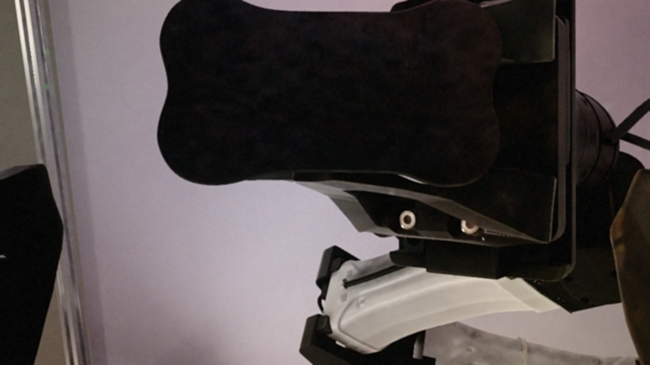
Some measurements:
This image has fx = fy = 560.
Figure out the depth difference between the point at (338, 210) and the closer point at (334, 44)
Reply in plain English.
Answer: The point at (338, 210) is 0.709 m farther back.
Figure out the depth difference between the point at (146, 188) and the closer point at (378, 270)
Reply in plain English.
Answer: The point at (146, 188) is 0.519 m farther back.
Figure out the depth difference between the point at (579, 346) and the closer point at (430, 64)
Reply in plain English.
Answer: The point at (579, 346) is 0.625 m farther back.
